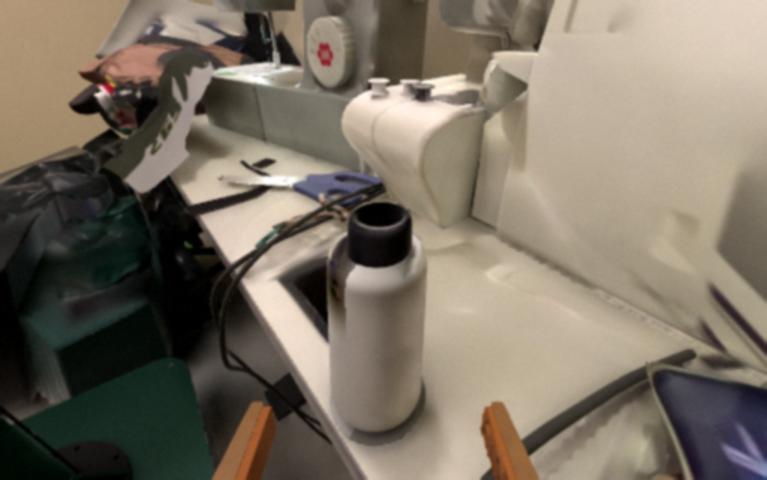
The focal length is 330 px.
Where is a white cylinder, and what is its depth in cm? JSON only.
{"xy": [358, 266], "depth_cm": 12.6}
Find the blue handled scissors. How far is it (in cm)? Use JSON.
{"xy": [306, 182], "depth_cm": 41.2}
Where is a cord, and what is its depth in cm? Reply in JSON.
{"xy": [623, 381], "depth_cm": 18.5}
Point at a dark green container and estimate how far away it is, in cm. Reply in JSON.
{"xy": [120, 338], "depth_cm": 83.3}
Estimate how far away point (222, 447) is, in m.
0.87
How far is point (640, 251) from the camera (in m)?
0.23
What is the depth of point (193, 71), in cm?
47.9
